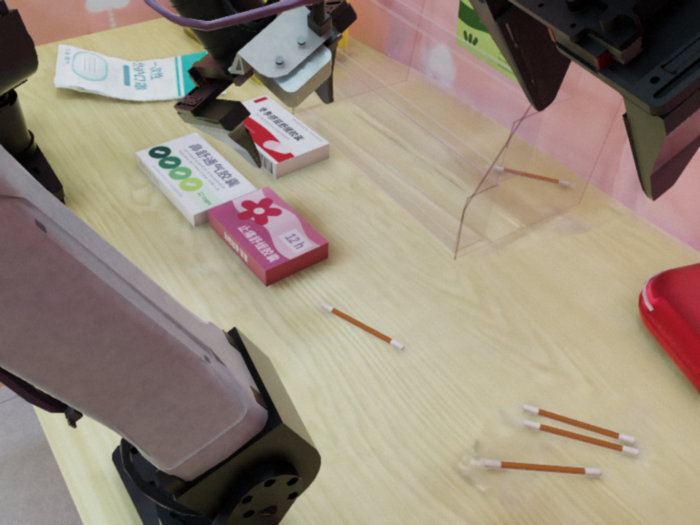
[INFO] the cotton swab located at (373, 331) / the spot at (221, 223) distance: 7 inches.
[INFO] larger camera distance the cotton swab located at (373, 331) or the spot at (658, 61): The cotton swab located at (373, 331).
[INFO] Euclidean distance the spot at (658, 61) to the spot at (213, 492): 11 inches.
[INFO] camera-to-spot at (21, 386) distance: 11 inches.
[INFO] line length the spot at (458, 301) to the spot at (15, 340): 18 inches.
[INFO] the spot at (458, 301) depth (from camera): 25 inches.
